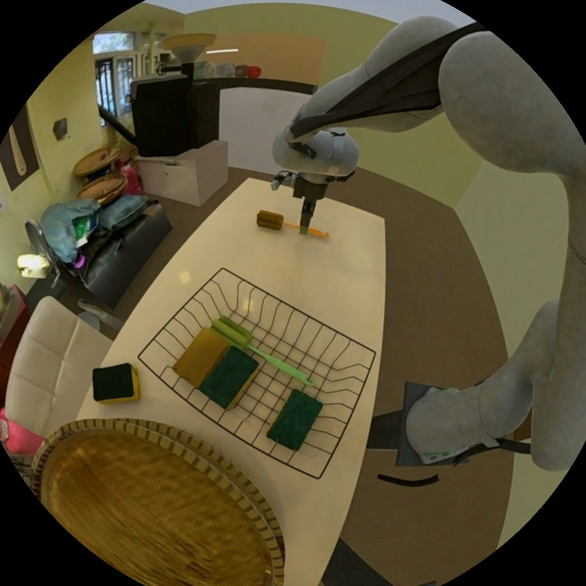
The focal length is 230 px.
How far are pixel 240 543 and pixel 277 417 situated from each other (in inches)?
9.09

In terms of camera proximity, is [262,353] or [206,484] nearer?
[206,484]

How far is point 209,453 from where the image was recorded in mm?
263

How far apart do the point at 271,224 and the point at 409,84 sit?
58.3 cm

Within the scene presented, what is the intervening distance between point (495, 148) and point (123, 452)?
49.4cm

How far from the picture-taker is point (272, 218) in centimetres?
66.0

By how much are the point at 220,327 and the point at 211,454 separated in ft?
0.78

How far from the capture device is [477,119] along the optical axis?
0.07 meters

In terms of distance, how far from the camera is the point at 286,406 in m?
0.37

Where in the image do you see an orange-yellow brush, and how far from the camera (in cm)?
[269,221], 67.1 cm

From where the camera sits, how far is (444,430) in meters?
0.29

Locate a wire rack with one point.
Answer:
[244,441]

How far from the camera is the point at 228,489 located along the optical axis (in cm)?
19.7

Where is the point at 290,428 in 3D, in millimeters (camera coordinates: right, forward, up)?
(-4, 345, -237)

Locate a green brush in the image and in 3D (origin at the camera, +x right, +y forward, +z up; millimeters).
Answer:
(228,329), at (-125, 423, -71)

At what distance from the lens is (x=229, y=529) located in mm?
174

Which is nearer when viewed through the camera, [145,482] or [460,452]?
[145,482]

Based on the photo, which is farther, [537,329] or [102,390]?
[102,390]

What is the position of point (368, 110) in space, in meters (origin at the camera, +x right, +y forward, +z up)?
(0.071, 0.156, 0.172)

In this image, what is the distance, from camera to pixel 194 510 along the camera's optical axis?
179 mm
